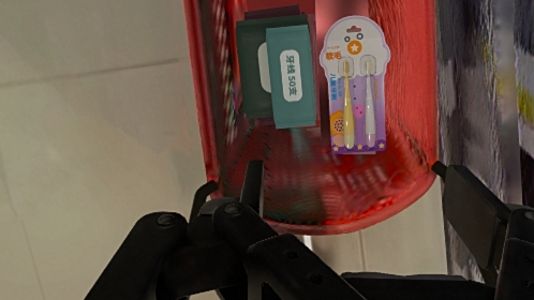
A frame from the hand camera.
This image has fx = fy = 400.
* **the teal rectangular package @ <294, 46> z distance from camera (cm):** 64.6
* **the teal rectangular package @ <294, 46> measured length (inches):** 6.7
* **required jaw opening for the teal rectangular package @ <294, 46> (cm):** 7.1
